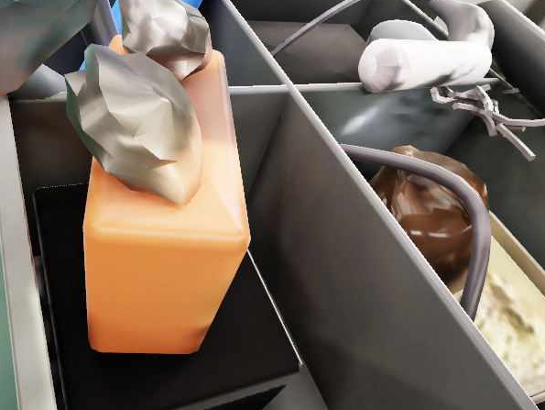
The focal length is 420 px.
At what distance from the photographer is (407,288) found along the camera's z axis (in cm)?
10.5

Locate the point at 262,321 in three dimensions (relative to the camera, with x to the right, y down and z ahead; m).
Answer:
(-0.003, 0.030, 0.106)

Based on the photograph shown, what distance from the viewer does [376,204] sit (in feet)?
0.368

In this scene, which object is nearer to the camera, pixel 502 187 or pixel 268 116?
pixel 268 116

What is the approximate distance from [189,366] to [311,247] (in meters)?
0.058

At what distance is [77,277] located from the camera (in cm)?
9.7

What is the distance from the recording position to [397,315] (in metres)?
0.108

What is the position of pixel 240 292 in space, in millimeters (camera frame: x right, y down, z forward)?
(-9, 23, 110)

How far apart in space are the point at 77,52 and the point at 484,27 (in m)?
0.158

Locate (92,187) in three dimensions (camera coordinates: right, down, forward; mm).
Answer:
(-27, -3, 60)

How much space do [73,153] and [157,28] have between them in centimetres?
5.7

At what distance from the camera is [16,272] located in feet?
0.217

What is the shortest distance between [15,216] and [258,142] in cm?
8.8

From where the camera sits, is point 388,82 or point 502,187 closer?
point 388,82

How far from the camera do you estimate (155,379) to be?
0.087m

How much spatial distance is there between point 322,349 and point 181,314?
0.240 ft

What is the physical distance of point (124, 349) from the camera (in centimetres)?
8.5

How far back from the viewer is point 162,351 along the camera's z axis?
0.291ft

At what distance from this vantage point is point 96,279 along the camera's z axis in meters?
0.064

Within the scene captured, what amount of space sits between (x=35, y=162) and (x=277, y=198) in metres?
0.078
